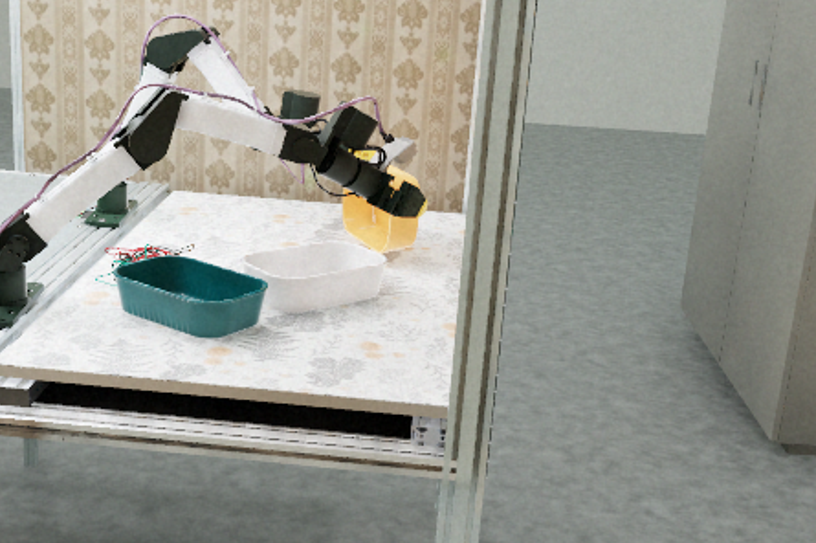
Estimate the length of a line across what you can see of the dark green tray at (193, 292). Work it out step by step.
Actual size ~ 25.8 cm
Edges: (113, 273), (260, 317)
Size in pixels = sqrt((260 - 113)**2 + (317 - 273)**2) = 153 px
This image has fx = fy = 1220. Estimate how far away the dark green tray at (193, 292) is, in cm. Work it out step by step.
Depth = focal length * actual size / size in pixels = 1220 * 25.8 / 153 = 205.7 cm
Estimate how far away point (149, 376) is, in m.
1.75
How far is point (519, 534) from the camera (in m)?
2.98
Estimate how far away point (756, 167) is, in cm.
378.5
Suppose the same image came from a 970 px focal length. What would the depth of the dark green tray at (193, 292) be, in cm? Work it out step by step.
Depth = focal length * actual size / size in pixels = 970 * 25.8 / 153 = 163.6 cm
